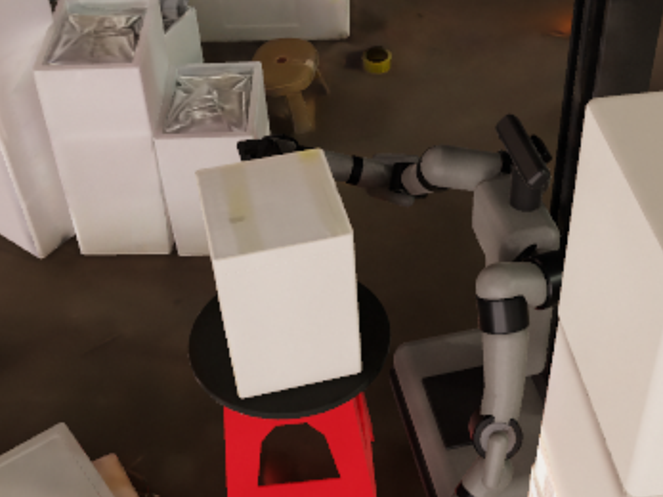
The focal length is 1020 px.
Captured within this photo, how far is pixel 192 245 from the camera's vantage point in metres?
2.905

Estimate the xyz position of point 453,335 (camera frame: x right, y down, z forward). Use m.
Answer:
(0.288, 0.205, 2.404)

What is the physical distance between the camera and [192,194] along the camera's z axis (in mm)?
2767

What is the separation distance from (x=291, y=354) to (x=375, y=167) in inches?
23.11

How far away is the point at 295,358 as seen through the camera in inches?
71.85

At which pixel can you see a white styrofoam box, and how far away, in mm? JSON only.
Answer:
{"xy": [128, 100], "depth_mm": 2567}

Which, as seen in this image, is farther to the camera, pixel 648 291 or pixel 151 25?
pixel 151 25

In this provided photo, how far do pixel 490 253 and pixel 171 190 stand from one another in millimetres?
1141

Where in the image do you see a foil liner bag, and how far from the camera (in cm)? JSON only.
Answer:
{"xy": [90, 29], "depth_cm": 265.5}

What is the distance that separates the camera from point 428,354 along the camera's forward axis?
2363mm

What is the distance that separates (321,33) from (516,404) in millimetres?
2254

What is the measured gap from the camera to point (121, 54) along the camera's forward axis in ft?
8.448

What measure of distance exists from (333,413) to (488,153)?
583mm

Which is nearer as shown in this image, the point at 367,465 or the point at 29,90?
the point at 367,465

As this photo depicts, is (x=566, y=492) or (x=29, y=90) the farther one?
(x=29, y=90)

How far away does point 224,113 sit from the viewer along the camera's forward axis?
8.924ft

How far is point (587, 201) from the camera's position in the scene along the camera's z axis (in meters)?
0.845

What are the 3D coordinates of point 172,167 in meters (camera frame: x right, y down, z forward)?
(-0.413, -0.212, 2.703)

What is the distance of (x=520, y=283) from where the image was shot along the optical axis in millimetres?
1714
